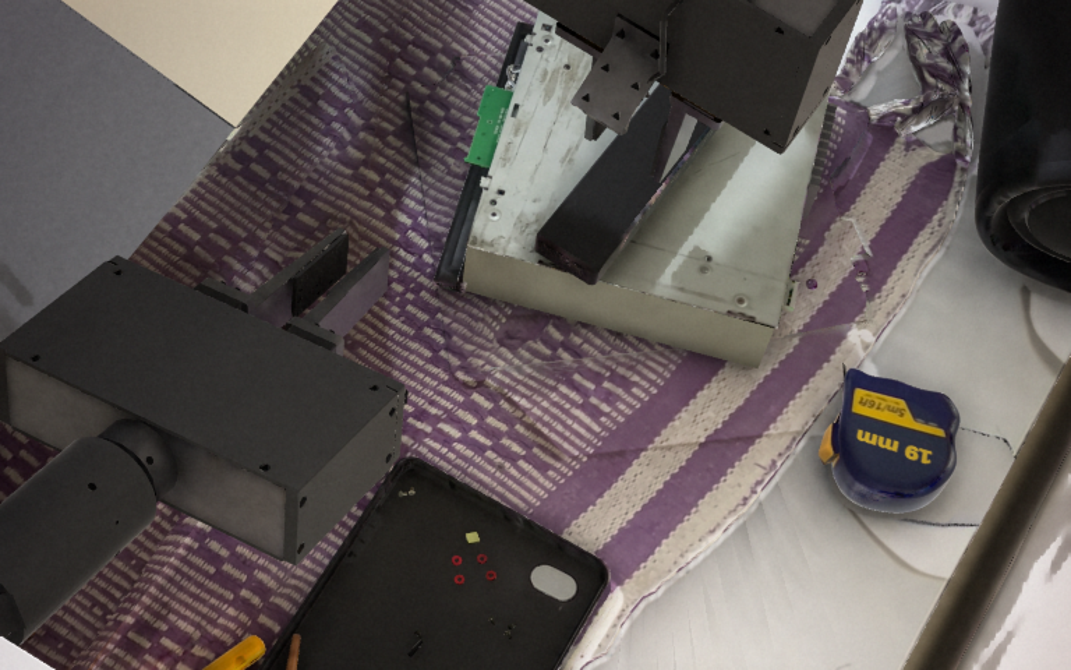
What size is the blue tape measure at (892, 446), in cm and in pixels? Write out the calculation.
True size ≈ 6.6 cm
Opposite edges: (828, 428), (956, 465)
Size in the image = √((956 − 828)² + (465 − 428)²) = 133 px
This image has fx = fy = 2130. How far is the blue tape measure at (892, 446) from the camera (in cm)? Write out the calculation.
Distance from the camera = focal length × true size / size in the image = 2130 × 6.6 / 133 = 105.7 cm
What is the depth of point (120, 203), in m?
1.576
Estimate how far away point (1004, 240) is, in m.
1.120
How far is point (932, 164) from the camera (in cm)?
117.9
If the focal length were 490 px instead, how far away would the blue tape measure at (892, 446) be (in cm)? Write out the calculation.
Distance from the camera = focal length × true size / size in the image = 490 × 6.6 / 133 = 24.3 cm
